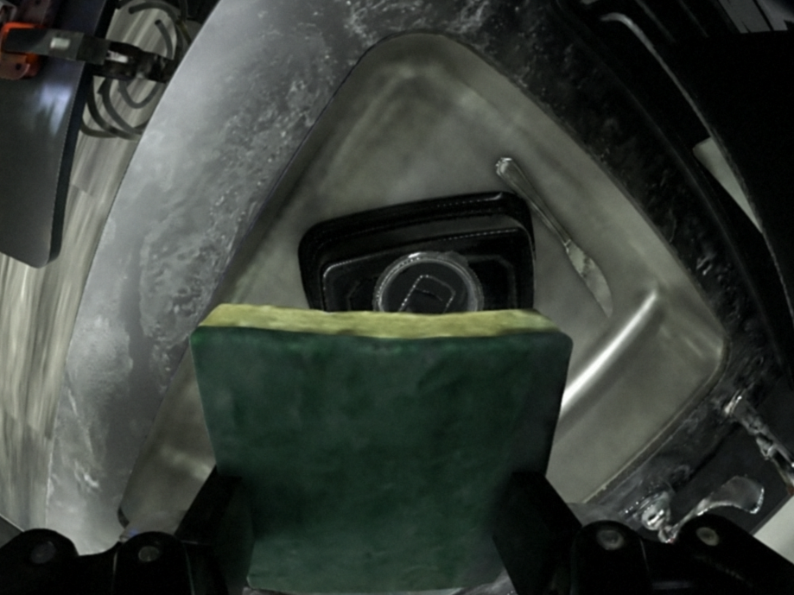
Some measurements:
[request] I need the approach-axis distance from the fingertips to the knife near (526, 185).
[a] 26.6 centimetres
[b] 51.1 centimetres
[c] 13.8 centimetres
[d] 7.2 centimetres
[reply] [a] 26.6 centimetres
[request] Along the approach direction, how far must the gripper still advance to reach the faucet handle near (743, 486)?
[a] 10.4 centimetres
[b] 6.3 centimetres
[c] 3.8 centimetres
[reply] [a] 10.4 centimetres
[request] Should you shift left or right to be lined up with the faucet handle near (743, 486)?
[a] left
[b] right
[reply] [b] right
